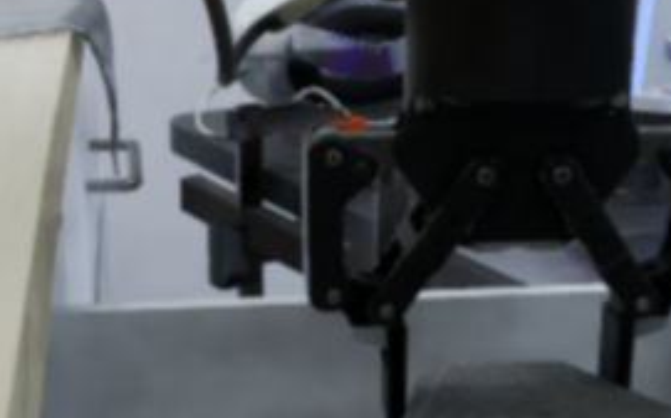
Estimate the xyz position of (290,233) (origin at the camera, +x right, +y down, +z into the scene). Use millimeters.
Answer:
(-29, 17, 943)

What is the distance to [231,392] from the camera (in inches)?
22.71

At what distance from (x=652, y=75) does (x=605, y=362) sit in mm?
465

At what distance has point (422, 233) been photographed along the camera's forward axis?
469 millimetres

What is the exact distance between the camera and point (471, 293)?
584 mm

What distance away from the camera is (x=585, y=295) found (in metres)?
0.59

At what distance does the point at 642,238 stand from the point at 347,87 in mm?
391

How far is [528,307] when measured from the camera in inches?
23.06

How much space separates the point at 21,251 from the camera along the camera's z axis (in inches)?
15.12

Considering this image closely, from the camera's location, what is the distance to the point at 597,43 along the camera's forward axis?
438mm

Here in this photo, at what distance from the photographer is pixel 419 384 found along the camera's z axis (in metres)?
0.51

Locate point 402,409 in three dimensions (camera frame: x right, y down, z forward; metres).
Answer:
(0.023, 0.070, 0.488)

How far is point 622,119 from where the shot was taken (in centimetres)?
46.7

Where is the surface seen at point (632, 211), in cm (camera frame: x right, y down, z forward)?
(17.8, 0.1, 84.5)
